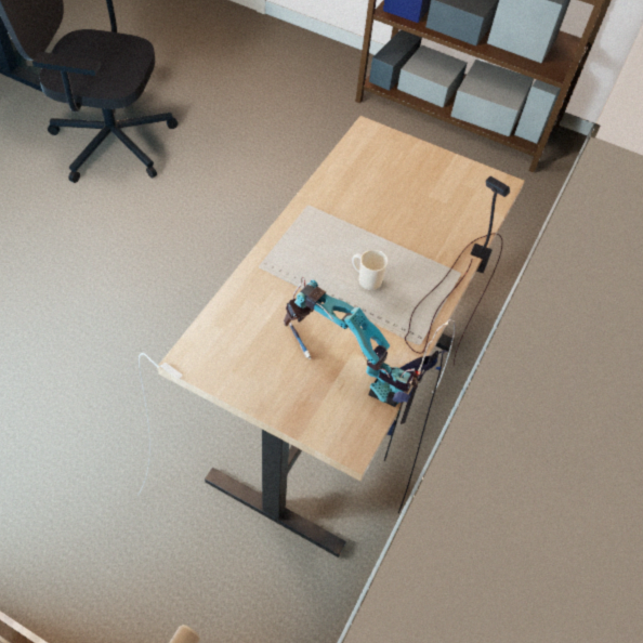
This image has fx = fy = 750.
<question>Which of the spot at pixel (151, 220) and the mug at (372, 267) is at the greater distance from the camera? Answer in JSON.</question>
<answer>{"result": "spot at pixel (151, 220)"}</answer>
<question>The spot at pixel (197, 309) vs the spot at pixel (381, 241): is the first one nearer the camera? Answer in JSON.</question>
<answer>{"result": false}</answer>
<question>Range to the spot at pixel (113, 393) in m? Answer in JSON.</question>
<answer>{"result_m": 2.97}</answer>
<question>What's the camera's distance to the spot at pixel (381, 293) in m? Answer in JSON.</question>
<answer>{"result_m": 2.21}</answer>
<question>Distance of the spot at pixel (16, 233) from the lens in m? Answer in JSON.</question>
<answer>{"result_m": 3.40}</answer>
